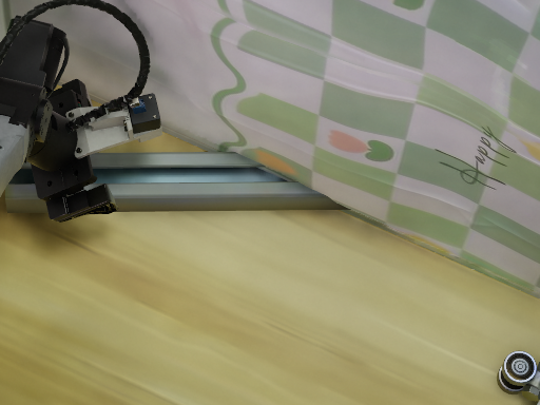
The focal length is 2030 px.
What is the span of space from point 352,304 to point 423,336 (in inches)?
3.30

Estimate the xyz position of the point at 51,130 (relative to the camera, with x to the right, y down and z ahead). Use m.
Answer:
(-0.215, -0.071, 1.998)

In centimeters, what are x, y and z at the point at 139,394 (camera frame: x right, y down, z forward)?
(-13.7, 20.3, 214.6)

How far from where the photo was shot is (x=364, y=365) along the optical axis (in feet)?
7.129

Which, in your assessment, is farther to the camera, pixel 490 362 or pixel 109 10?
pixel 490 362

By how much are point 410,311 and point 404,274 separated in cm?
4.3

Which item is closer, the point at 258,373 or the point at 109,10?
the point at 109,10

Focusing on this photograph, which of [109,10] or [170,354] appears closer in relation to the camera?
[109,10]

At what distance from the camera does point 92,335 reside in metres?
2.166

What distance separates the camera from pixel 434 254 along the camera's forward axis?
2.224 metres

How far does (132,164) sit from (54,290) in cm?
16.0

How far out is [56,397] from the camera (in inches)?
84.22

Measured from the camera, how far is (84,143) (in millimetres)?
2038

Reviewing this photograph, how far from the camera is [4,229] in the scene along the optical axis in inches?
86.78

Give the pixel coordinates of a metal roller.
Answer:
(523, 366)

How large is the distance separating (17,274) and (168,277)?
0.162 m

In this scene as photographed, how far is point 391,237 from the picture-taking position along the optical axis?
2.228 m

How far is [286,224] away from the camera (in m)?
2.227
